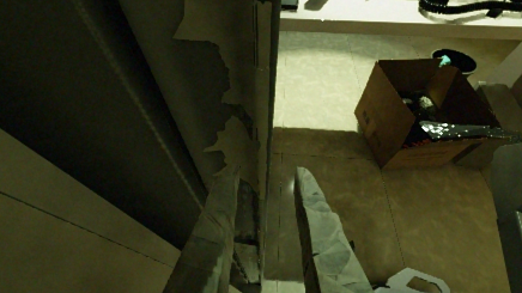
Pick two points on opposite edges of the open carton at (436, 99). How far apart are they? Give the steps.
Actual span ~ 62.9 cm
Edges: (433, 58), (441, 164)
Apparent span = sqrt((441 - 433)**2 + (164 - 58)**2) = 106 px
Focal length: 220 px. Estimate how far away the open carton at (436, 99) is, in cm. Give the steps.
Depth = focal length * actual span / apparent span = 220 * 62.9 / 106 = 130.5 cm
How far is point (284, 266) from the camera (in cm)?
105.1
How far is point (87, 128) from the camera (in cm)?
13.0
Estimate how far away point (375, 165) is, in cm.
136.3
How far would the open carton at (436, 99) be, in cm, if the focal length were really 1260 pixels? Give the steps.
Depth = focal length * actual span / apparent span = 1260 * 62.9 / 106 = 747.7 cm
